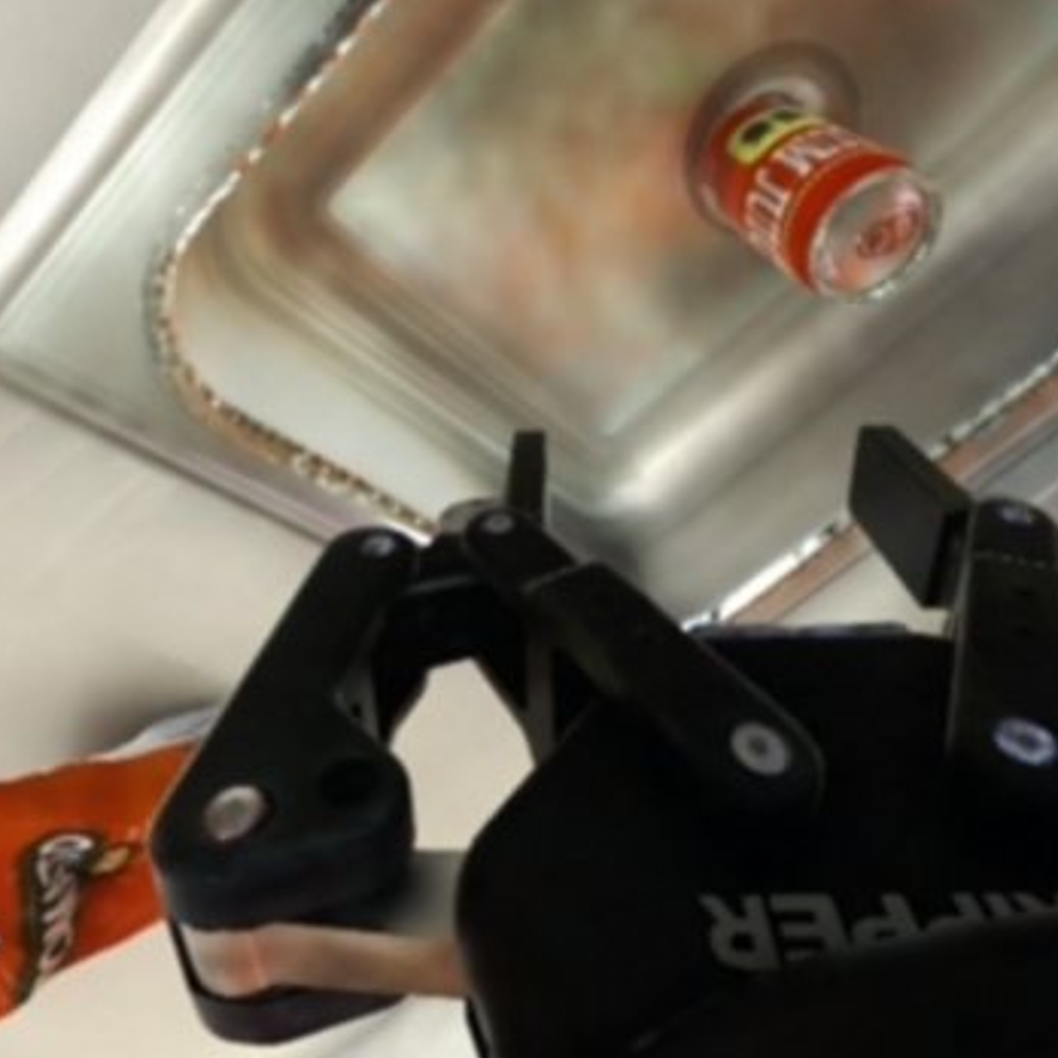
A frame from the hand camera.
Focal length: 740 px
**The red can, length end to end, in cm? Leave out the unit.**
10.8

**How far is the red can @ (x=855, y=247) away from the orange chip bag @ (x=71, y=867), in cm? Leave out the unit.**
37.7

